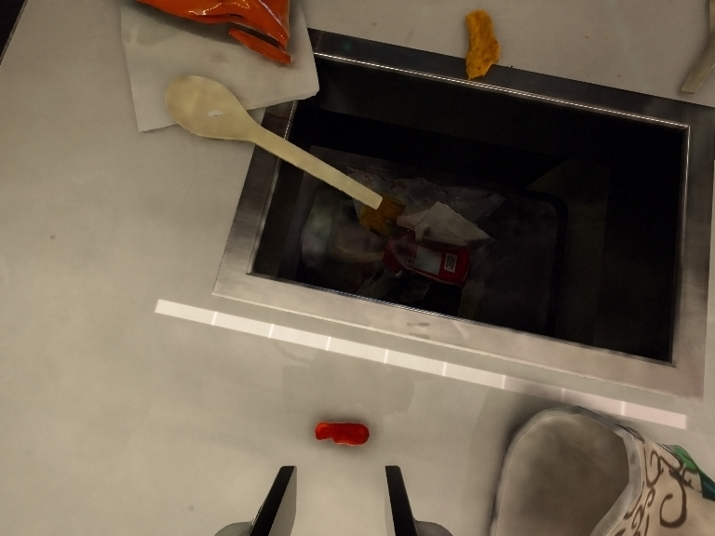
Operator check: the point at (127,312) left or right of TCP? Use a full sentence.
To center on the point at (127,312), the arm must translate left.
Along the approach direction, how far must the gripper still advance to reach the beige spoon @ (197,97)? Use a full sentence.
Measured along the approach axis, the fingertips are short of the beige spoon @ (197,97) by 2.6 cm.
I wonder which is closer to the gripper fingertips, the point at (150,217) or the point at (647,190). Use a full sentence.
From the fingertips, the nearer of the point at (150,217) and the point at (647,190) is the point at (150,217).
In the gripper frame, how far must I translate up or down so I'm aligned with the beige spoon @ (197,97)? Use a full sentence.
Relative to where the jaws point in the wrist view, the beige spoon @ (197,97) is 20.9 cm up.
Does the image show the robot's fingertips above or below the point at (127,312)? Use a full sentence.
The robot's fingertips appear below the point at (127,312) in the image.
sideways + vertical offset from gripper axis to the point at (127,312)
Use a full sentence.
To center the point at (127,312) on the tool axis, the gripper moves 12.8 cm left and 7.4 cm up.
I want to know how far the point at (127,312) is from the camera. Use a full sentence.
The point at (127,312) has a depth from the camera of 15.3 cm.
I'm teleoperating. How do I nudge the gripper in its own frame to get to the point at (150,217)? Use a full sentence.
The TCP reaches the point at (150,217) after a tool-frame translation of 12.0 cm left, 13.2 cm up and 3.1 cm forward.
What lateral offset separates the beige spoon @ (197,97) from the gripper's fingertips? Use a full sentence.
Seen from the wrist camera, the beige spoon @ (197,97) is offset from the fingertips by 9.4 cm left.
